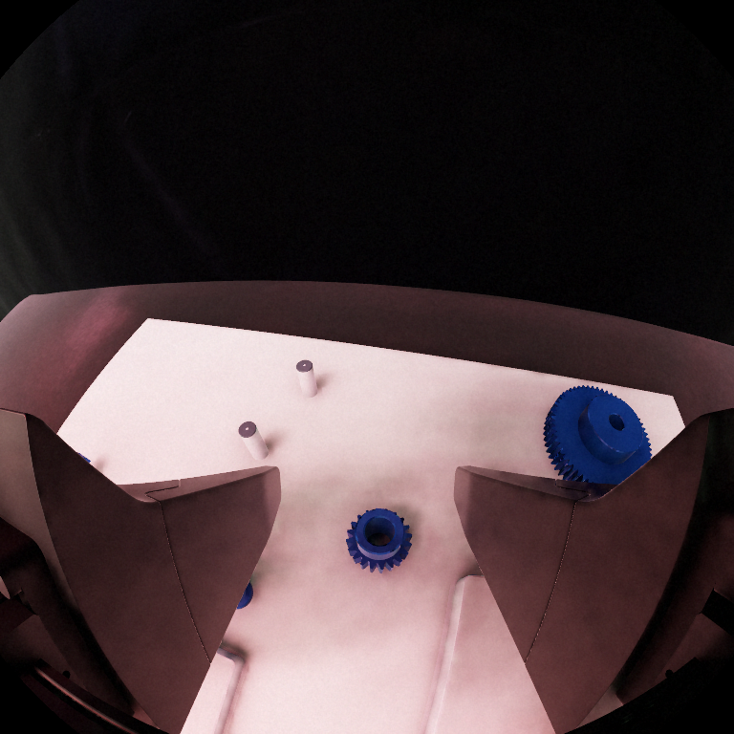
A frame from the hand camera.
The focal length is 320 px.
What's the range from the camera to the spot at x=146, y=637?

Around 2.6 centimeters.

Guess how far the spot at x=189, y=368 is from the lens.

About 16.9 centimeters.

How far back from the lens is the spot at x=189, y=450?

13.2 centimeters, roughly.

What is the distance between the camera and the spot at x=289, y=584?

Looks like 9.4 centimeters.

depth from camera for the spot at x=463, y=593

About 8.0 centimeters.

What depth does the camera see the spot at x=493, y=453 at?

Looks like 13.0 centimeters.

